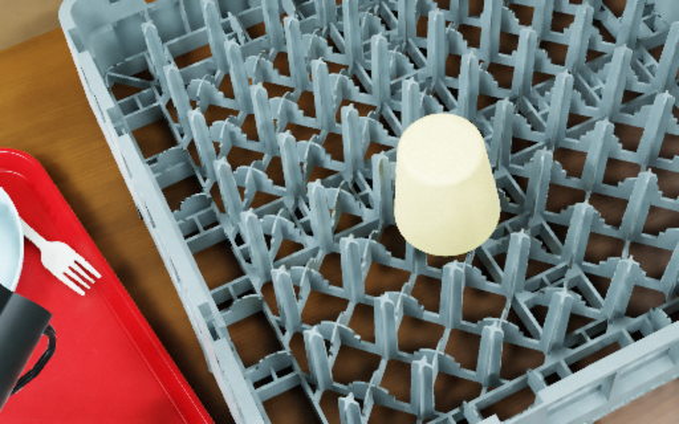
The grey blue dishwasher rack seen at (97, 29) is at a depth of 0.848m.
The depth of the white fork seen at (57, 261) is 0.788m.
The distance from the camera to the point at (442, 415) is 0.684m.
The estimated depth of the point at (223, 184) from the camera is 0.733m.
In camera coordinates, the point at (352, 323) has a depth of 0.749m.
The real-world distance between the grey blue dishwasher rack seen at (97, 29) and the white fork seen at (57, 261) is approximately 0.206m.
